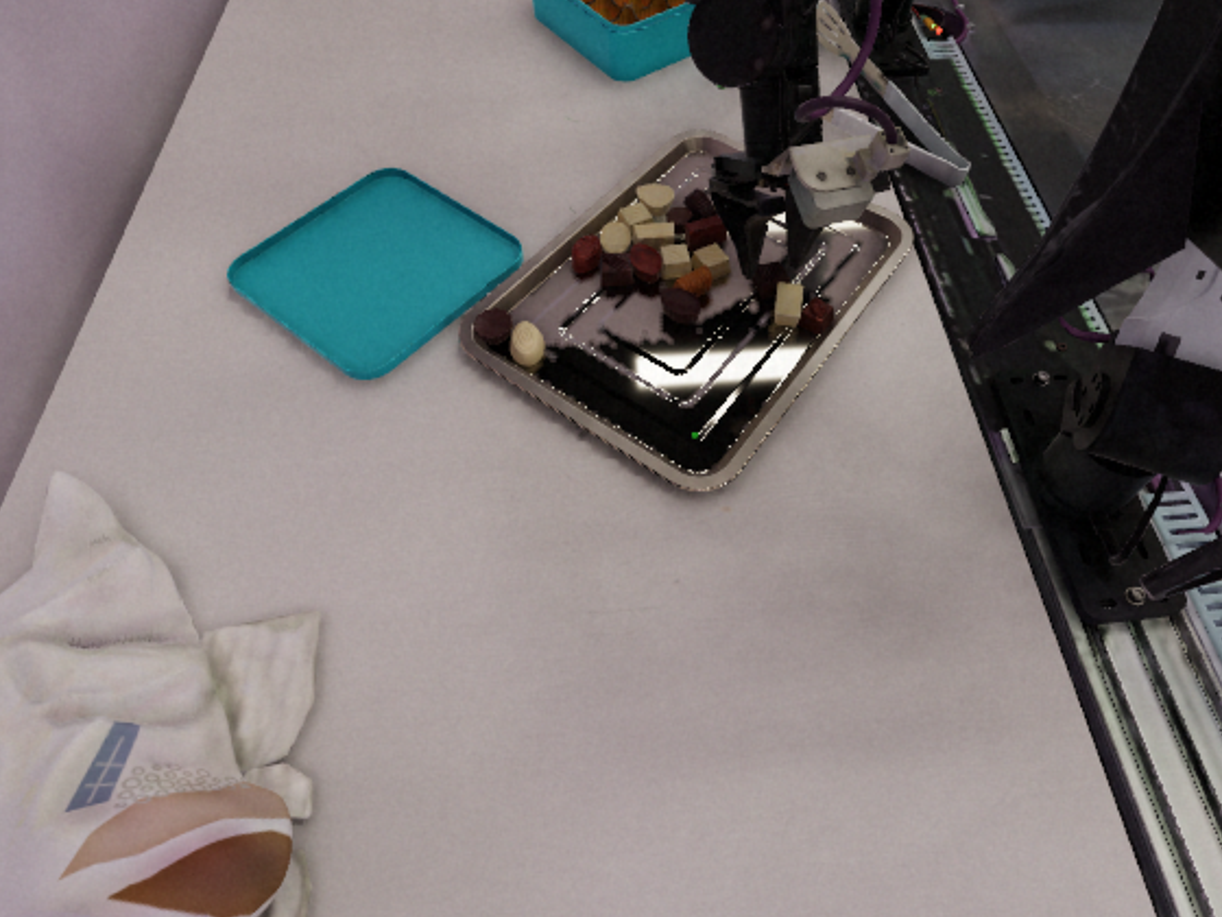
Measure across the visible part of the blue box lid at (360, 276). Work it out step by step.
True span ≈ 19.0 cm
Edges: (290, 333), (456, 200)
Span in pixels = sqrt((456 - 290)^2 + (333 - 200)^2) = 213 px
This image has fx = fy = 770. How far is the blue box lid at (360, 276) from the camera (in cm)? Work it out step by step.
Distance = focal length * true span / span in pixels = 770 * 19.0 / 213 = 68.7 cm
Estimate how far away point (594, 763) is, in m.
0.449
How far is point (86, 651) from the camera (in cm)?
44.9
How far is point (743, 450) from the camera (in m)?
0.558
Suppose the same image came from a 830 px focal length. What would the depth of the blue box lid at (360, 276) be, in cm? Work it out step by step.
Distance = focal length * true span / span in pixels = 830 * 19.0 / 213 = 74.0 cm
